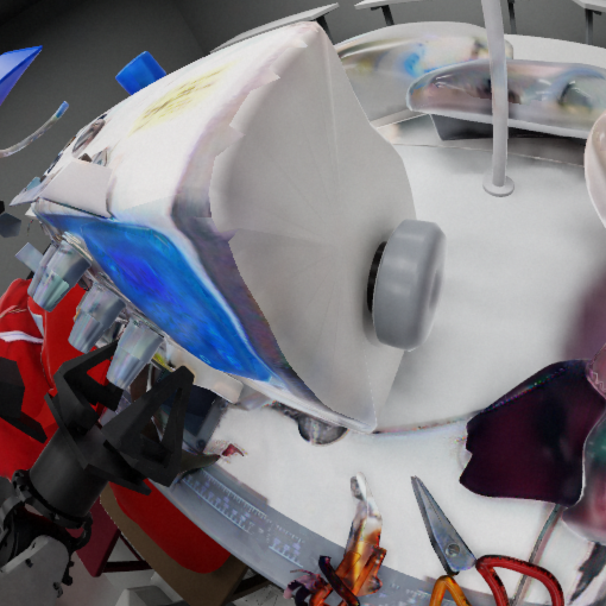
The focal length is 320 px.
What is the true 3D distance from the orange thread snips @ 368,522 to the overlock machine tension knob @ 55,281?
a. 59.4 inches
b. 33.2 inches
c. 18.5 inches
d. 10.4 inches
d
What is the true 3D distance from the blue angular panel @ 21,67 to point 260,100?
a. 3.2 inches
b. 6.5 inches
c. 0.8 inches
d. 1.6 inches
b
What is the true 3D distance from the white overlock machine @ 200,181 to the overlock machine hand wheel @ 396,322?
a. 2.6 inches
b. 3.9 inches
b
